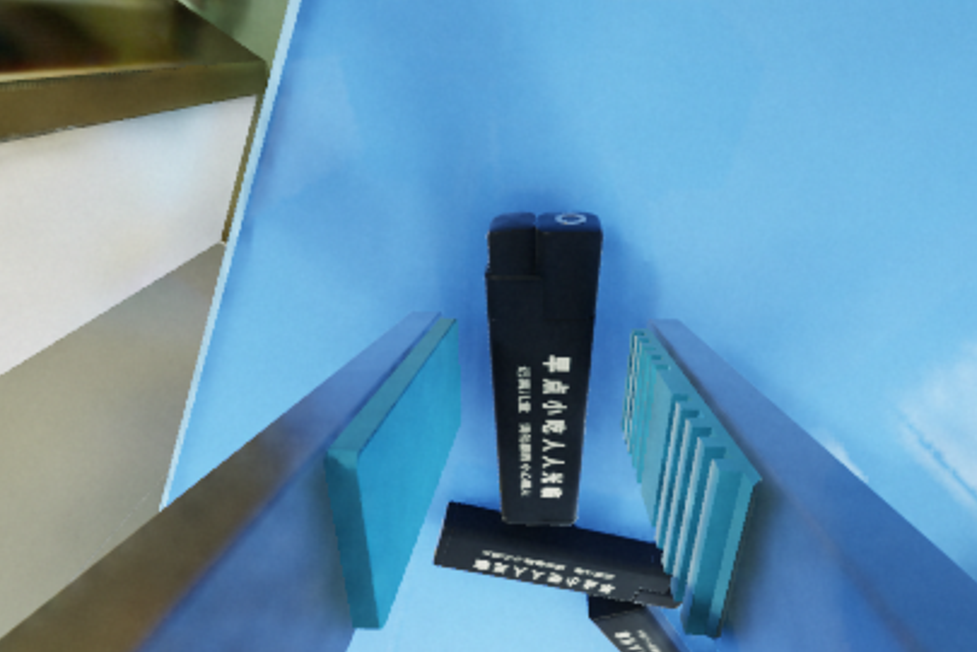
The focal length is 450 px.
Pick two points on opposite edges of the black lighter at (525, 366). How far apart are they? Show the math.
True size ≈ 2.0 cm
Edge pixels: (490, 365), (590, 370)
Size in pixels = sqrt((590 - 490)^2 + (370 - 365)^2) = 100 px
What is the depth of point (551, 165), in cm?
7.6
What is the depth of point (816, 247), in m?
0.083
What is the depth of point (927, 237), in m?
0.082
